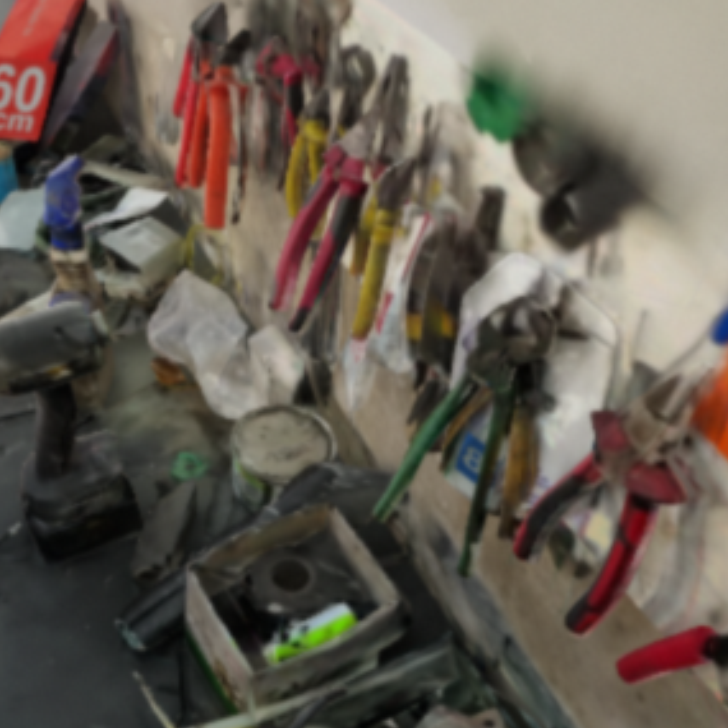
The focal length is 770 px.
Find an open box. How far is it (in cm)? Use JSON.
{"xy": [243, 675], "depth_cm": 56.3}
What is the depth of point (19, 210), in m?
1.132
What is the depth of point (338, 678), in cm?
62.0
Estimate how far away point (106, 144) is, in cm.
128.6
